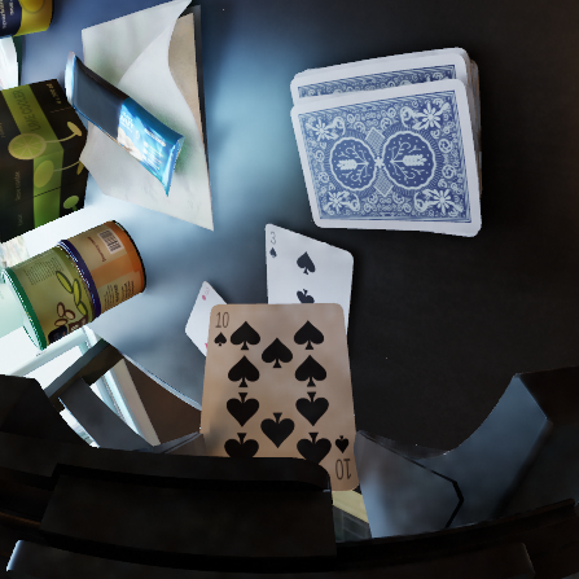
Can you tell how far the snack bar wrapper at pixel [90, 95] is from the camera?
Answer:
26.8 centimeters
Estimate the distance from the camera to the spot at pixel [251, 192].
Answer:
25.5 centimeters
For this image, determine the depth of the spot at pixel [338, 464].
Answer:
15.7 centimeters
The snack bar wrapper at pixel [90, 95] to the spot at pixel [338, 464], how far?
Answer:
29.4 centimeters
